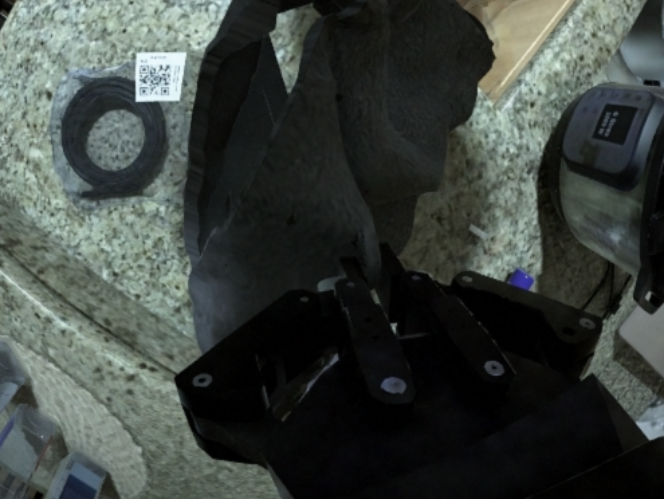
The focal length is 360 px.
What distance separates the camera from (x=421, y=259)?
44.2 centimetres

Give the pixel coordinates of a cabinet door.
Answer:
(541,2)

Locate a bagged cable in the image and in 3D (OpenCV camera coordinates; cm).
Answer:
[120,137], at (-21.9, -11.7, 31.9)

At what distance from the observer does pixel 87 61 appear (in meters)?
0.296

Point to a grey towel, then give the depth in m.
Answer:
[413, 48], 0.202 m

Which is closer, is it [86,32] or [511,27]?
[86,32]

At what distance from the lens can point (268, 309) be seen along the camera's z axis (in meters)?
0.113

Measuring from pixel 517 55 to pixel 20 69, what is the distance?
71.4 centimetres

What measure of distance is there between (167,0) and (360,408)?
0.405m

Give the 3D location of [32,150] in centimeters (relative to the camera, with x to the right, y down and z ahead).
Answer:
(-36.1, -11.9, 32.0)

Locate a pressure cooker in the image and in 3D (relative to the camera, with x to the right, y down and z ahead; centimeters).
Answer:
[627, 120], at (29.2, -12.3, 25.7)

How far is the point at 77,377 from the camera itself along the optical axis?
1.035 feet

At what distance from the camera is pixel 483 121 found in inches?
15.14

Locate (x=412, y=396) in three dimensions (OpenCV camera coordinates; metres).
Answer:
(0.017, 0.030, 0.070)

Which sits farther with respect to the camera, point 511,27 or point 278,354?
point 511,27

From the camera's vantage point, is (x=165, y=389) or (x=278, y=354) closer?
(x=278, y=354)

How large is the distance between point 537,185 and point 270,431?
1.541ft

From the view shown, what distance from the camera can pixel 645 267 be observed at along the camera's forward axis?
0.891ft

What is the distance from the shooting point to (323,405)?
79 mm

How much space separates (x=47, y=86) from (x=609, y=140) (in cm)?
61.2

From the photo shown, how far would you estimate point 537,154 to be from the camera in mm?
409
